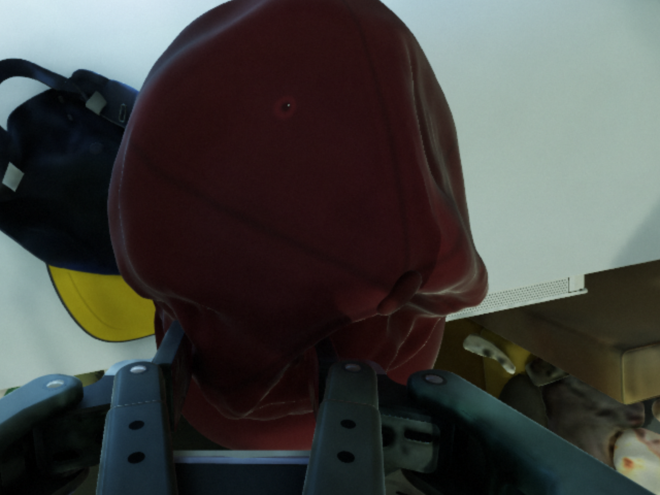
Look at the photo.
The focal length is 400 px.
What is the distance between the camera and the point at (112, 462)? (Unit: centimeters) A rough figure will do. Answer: 6 cm, roughly.
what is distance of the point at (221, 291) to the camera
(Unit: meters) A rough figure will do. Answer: Depth: 0.10 m.
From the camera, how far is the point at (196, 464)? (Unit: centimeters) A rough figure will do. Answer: Depth: 7 cm.
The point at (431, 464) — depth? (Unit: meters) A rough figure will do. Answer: 0.10 m from the camera.
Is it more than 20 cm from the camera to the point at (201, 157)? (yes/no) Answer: no
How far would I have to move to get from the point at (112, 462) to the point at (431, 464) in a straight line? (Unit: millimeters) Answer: Roughly 74 mm in a straight line.
